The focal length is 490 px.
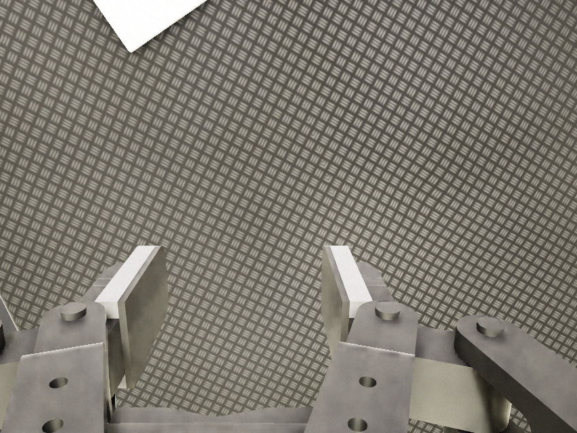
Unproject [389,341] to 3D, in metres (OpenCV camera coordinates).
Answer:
(0.018, 0.023, 0.089)

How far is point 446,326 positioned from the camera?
0.436 meters

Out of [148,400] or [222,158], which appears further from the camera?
[148,400]

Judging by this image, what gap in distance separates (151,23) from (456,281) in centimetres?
32.3

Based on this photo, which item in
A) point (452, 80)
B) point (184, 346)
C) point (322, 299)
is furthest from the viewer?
point (184, 346)

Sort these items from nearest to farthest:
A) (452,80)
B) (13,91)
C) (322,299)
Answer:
(322,299), (13,91), (452,80)

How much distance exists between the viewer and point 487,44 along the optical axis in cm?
38.4

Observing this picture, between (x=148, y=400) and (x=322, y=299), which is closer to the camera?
(x=322, y=299)

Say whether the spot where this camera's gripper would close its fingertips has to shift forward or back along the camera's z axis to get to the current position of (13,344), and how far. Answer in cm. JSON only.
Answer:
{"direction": "back", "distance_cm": 4.4}

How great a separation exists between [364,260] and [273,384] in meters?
0.137

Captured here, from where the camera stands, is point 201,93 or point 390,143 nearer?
point 201,93

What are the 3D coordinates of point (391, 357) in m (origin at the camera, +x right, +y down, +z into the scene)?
(0.016, 0.022, 0.075)

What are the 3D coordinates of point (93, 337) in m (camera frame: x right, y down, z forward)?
(-0.036, 0.022, 0.088)

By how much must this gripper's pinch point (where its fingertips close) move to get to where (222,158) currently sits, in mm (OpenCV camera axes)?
(-39, -64, 242)

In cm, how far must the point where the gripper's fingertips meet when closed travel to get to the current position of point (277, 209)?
25.7

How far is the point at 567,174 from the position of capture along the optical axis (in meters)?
0.416

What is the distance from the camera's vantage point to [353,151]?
0.391 meters

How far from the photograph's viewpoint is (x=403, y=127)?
1.283 feet

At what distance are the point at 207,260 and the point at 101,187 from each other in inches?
3.97

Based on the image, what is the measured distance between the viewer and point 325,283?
0.441 ft

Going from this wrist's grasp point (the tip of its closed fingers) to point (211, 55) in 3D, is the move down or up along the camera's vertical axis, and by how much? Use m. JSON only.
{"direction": "up", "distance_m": 0.139}

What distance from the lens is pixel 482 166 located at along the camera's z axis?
1.332 ft

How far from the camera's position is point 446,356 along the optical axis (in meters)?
0.093

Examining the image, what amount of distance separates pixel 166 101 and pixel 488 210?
278mm

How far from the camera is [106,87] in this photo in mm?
359

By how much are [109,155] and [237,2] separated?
0.492 feet

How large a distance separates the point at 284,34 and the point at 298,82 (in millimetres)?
37
